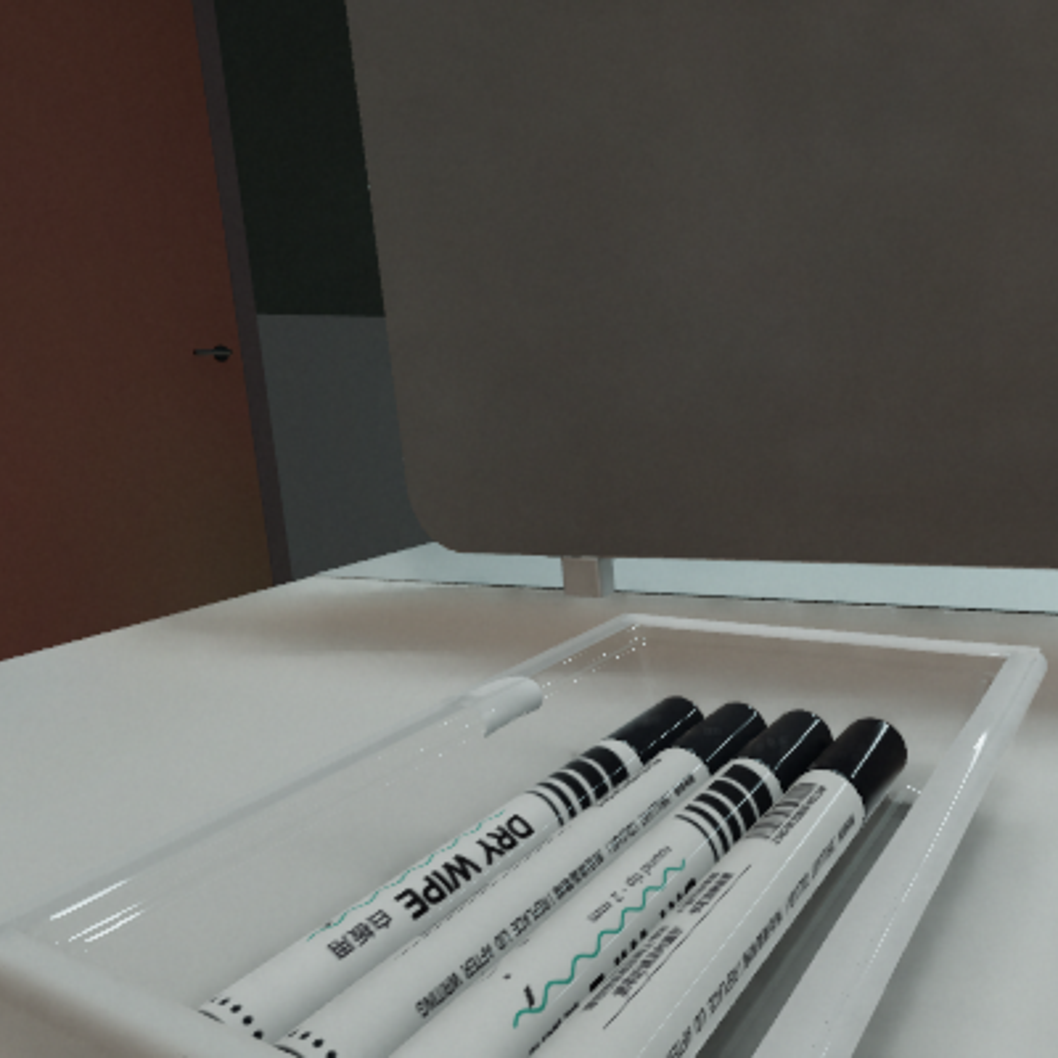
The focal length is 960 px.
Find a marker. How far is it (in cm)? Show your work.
Position in the image: (715, 924)
Edges: (674, 905), (750, 978)
Size in pixels = sqrt((750 - 674)**2 + (978 - 905)**2) = 105 px
Physical size ~ 1.5 cm
Depth = focal length * physical size / size in pixels = 960 * 1.5 / 105 = 13.7 cm
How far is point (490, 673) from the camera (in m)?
0.334
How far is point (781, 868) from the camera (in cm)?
15.6
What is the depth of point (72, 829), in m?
0.233
